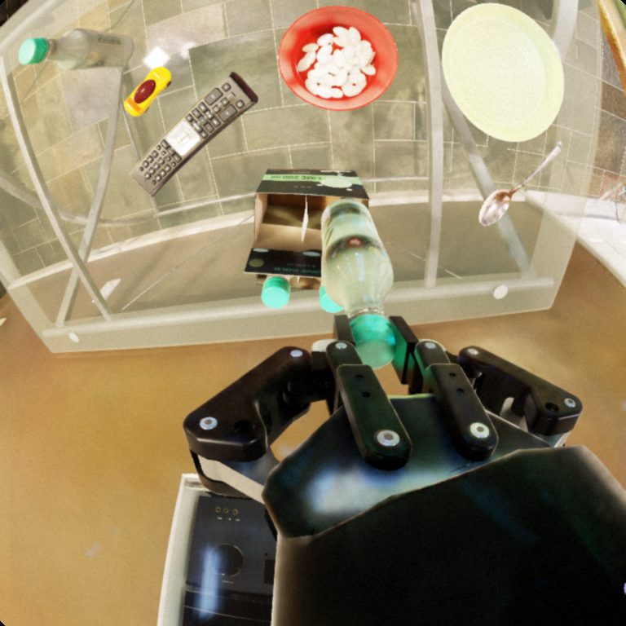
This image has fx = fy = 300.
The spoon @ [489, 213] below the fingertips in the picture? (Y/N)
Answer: N
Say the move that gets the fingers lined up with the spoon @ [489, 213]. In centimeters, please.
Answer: right: 23 centimeters, up: 7 centimeters
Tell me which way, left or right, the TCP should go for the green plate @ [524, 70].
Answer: right
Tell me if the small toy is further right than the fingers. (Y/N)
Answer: N
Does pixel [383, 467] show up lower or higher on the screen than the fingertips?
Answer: lower
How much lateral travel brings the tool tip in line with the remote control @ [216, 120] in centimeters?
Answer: left: 14 centimeters
